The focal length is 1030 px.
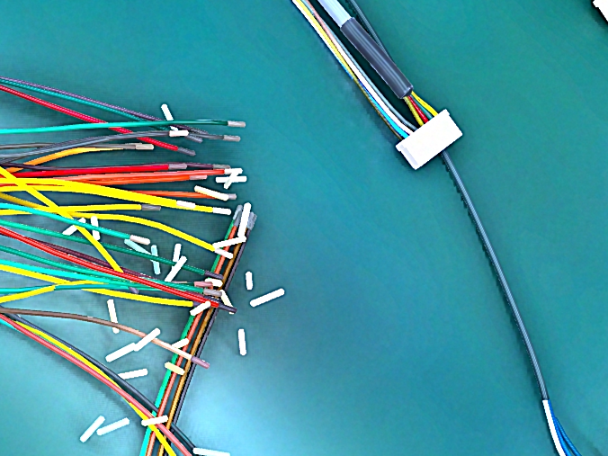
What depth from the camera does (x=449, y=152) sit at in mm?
357

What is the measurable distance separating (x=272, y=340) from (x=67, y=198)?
0.245 feet

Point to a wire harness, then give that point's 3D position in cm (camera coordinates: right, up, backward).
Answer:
[434,143], at (4.3, 2.8, -34.7)

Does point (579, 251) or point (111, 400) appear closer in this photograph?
point (111, 400)

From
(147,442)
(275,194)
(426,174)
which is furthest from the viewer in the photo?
(426,174)

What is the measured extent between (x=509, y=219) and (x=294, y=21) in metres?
0.100

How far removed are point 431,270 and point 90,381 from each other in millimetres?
118

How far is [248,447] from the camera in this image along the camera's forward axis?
297mm

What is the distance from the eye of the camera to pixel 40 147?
0.971 ft

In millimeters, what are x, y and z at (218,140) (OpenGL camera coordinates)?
(-27, 28, -328)

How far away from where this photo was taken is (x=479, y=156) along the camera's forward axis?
0.361 metres

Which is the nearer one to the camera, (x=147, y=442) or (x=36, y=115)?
(x=147, y=442)

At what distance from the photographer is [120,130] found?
31.2cm

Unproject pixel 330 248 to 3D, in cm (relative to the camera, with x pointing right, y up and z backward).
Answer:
(0.8, -0.7, -32.8)

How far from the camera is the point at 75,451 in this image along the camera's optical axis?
0.279 m

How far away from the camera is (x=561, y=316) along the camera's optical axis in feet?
1.147

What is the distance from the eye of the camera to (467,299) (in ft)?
1.113

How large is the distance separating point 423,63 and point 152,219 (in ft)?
0.385
